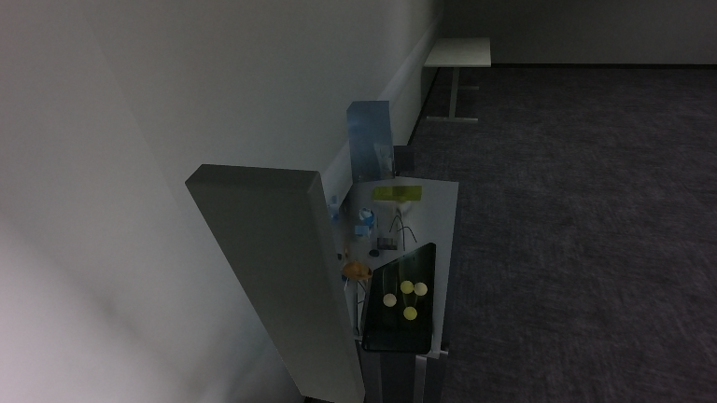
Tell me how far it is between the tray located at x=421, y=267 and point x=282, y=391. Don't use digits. seven hundred seventy millimetres
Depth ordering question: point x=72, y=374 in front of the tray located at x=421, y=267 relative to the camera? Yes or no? yes
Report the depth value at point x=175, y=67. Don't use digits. six hundred eighty-seven millimetres
